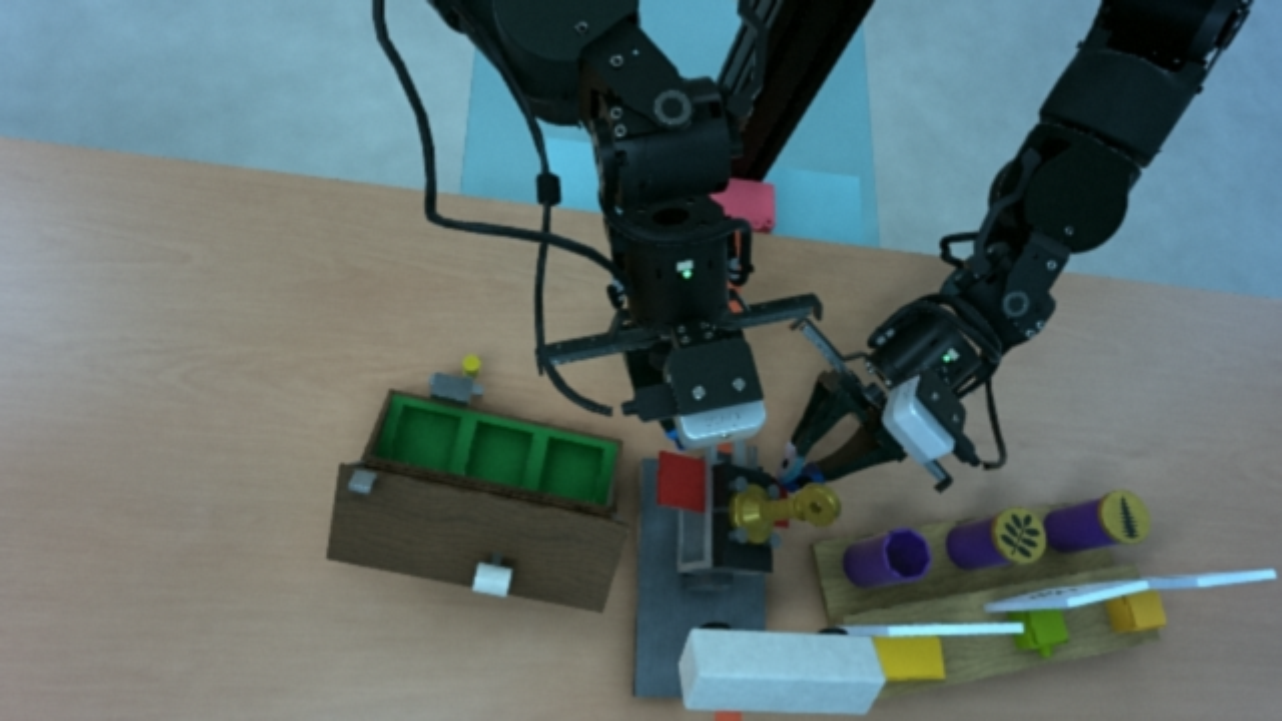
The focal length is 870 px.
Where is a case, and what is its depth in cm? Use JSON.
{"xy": [553, 483], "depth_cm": 64.6}
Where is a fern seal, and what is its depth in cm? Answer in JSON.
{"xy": [1114, 511], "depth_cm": 64.5}
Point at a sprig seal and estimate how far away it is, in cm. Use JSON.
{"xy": [1020, 525], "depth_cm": 62.6}
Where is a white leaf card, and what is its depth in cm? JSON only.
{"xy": [922, 647], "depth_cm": 61.2}
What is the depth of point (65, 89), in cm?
145.5
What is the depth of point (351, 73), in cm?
156.9
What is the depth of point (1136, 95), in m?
0.556
